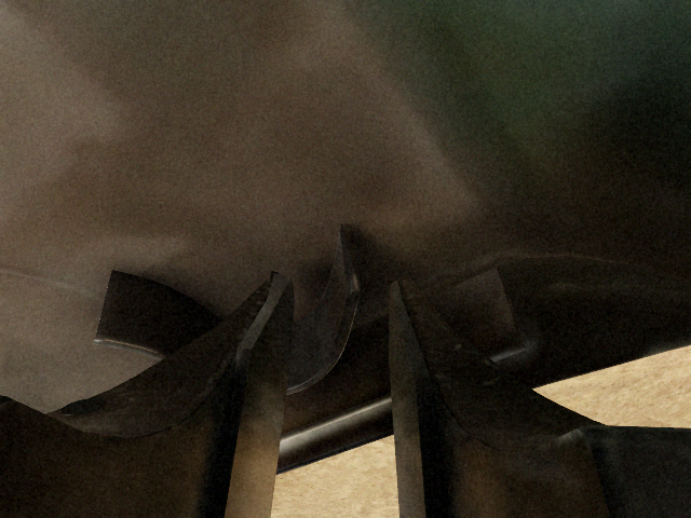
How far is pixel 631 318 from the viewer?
12.7 centimetres

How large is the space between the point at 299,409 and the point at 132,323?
2.00 inches

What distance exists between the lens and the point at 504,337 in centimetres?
13.9

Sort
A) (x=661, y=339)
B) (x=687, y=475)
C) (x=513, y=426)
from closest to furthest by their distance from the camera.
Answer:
(x=687, y=475), (x=513, y=426), (x=661, y=339)

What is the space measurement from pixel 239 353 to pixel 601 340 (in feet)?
0.26

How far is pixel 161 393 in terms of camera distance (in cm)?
7.8

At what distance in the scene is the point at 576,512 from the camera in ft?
0.11

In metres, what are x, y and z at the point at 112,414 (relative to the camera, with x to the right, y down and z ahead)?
(-0.027, 0.018, 0.068)

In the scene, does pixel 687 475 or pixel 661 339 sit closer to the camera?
pixel 687 475

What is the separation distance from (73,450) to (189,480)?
0.105 ft

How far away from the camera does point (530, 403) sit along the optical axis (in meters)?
0.07

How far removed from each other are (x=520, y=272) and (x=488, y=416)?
0.289 feet

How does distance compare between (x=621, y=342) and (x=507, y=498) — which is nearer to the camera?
(x=507, y=498)

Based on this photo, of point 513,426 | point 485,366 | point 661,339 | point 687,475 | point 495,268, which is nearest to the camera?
point 687,475

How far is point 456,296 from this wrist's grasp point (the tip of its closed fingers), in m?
0.03

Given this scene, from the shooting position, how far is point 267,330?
0.10 meters

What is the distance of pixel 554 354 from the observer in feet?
0.44

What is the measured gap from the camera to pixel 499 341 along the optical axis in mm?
139

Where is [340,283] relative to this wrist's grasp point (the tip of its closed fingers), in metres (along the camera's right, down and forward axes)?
(0.001, 0.003, 0.002)

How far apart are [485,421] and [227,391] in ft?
0.13

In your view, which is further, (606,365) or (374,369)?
(374,369)

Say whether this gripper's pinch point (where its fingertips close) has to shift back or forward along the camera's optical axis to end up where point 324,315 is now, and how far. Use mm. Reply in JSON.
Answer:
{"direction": "forward", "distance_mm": 18}

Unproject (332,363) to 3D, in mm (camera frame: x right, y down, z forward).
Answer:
(-3, 26, 150)

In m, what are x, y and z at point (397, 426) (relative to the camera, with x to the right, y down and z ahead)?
(0.011, 0.035, 0.123)

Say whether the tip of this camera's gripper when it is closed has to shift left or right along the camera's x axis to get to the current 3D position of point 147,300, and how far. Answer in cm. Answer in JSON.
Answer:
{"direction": "left", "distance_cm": 4.7}

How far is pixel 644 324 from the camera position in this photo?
0.410 ft

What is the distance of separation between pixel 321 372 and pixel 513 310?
0.166ft
